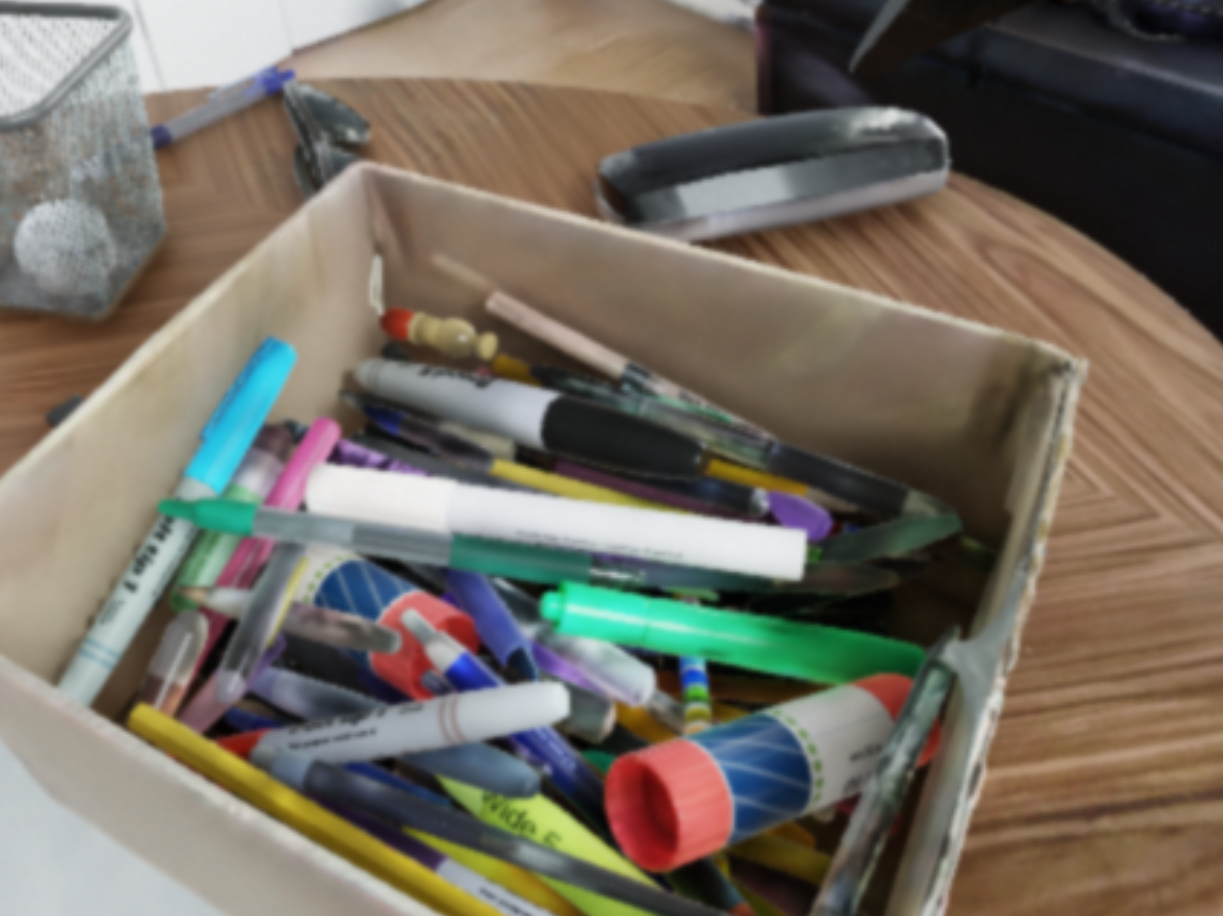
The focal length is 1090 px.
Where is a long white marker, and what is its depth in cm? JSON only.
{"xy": [654, 541], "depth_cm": 30.7}
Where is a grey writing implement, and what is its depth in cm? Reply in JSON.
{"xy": [357, 793], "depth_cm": 25.9}
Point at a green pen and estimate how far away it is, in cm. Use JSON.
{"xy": [481, 559], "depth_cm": 31.0}
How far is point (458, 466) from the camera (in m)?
0.349
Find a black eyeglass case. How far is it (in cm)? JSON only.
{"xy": [675, 195], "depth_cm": 47.8}
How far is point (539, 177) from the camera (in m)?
0.544
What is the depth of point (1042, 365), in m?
0.282
